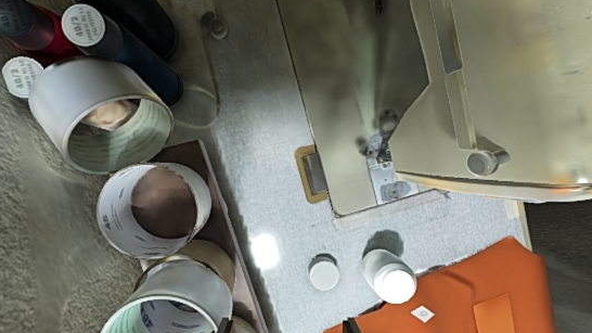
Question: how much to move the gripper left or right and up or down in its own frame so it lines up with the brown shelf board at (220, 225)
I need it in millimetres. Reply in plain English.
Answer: Move the gripper 67 millimetres left and 31 millimetres up.

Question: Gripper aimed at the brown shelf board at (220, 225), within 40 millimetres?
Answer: No

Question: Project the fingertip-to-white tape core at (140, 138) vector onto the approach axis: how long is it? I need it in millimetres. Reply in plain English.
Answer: 107 millimetres.

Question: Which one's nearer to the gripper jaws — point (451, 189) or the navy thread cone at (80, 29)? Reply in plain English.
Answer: Closest is point (451, 189).

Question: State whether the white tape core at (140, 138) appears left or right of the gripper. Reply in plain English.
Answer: Confirmed: left.

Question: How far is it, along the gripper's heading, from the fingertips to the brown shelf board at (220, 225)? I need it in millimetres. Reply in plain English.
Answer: 106 millimetres along the approach axis.

